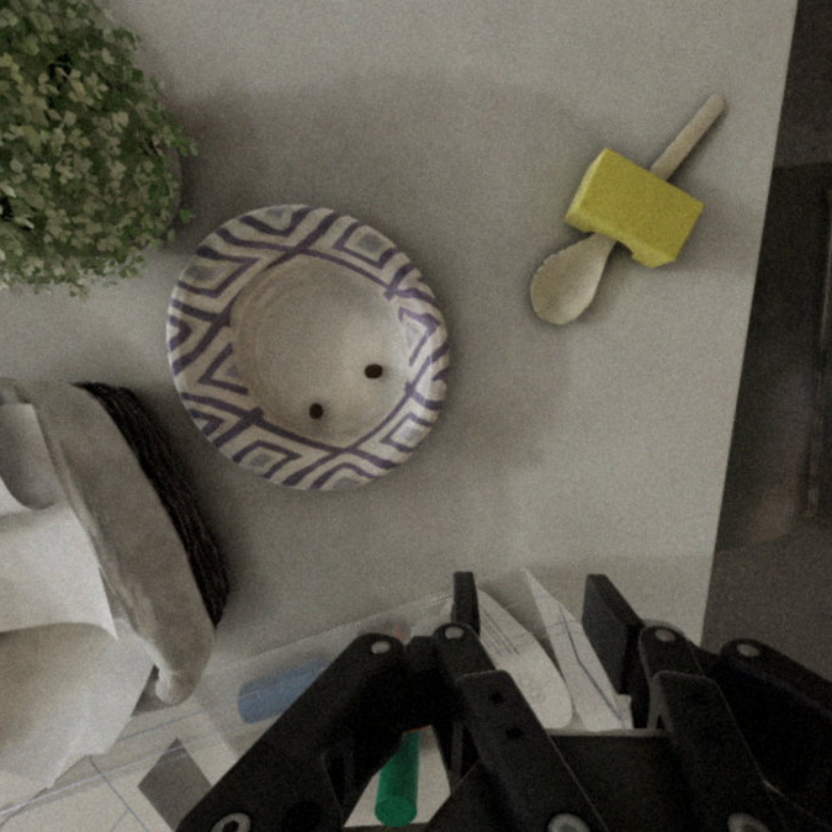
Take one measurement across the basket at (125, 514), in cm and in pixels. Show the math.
Real size ≈ 17.0 cm
Edge pixels: (59, 379), (198, 681)
Size in the image = √((198 − 59)² + (681 − 379)²) = 332 px
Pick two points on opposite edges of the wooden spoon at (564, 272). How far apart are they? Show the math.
Real size ≈ 3.5 cm
Edge pixels: (542, 263), (597, 287)
Size in the image = √((597 − 542)² + (287 − 263)²) = 60 px
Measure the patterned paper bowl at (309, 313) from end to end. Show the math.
Real size ≈ 14.8 cm
Edge pixels: (307, 206), (307, 490)
Size in the image = 490 − 206 = 284 px
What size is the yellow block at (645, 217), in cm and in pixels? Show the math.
Real size ≈ 6.3 cm
Edge pixels: (581, 182), (686, 239)
Size in the image = √((686 − 581)² + (239 − 182)²) = 119 px
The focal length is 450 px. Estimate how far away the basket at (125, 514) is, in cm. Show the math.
Depth = focal length × real size ÷ size in the image = 450 × 17.0 ÷ 332 = 23.0 cm
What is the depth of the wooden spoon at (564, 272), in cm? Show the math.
Depth = focal length × real size ÷ size in the image = 450 × 3.5 ÷ 60 = 26.2 cm
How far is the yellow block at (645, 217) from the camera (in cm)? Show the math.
Depth = focal length × real size ÷ size in the image = 450 × 6.3 ÷ 119 = 23.8 cm
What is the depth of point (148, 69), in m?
0.235
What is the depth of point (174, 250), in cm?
26.0
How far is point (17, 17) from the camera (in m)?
0.145
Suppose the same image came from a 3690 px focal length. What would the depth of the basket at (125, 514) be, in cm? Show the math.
Depth = focal length × real size ÷ size in the image = 3690 × 17.0 ÷ 332 = 188.9 cm
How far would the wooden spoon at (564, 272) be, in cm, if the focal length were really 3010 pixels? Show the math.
Depth = focal length × real size ÷ size in the image = 3010 × 3.5 ÷ 60 = 175.6 cm
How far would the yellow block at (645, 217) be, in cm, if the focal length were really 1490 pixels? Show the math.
Depth = focal length × real size ÷ size in the image = 1490 × 6.3 ÷ 119 = 78.9 cm
